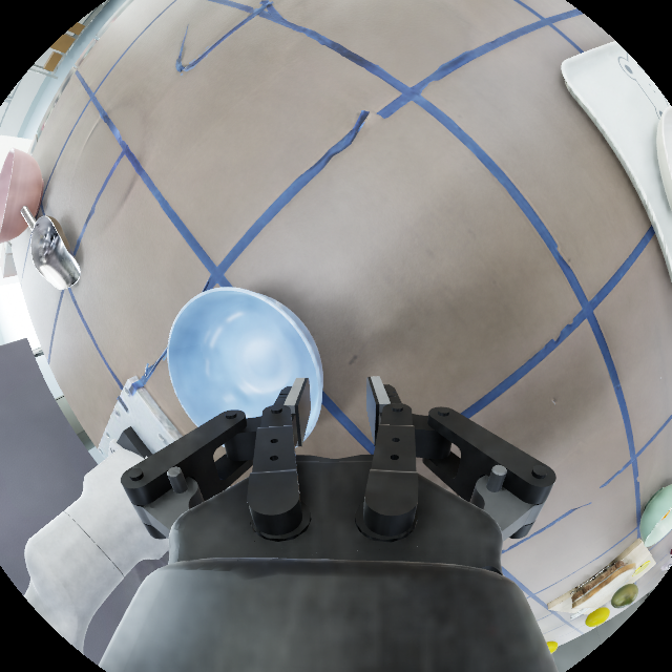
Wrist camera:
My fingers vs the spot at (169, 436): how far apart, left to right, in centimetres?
20.6 centimetres left, more or less.
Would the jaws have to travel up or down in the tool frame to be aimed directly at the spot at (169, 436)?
In gripper coordinates, the vertical direction toward the spot at (169, 436) is down.
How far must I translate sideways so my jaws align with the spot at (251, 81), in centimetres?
Roughly 8.7 centimetres left for the spot at (251, 81).
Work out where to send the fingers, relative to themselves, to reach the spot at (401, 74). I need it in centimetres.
Move the gripper 5.5 centimetres right, 25.2 centimetres up and 7.2 centimetres forward.
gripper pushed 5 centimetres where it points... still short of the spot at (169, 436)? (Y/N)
Y.
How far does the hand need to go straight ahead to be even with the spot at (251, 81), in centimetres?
About 9.8 centimetres, forward only.
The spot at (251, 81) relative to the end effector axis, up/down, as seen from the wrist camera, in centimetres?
Nudge it 27.0 centimetres up.
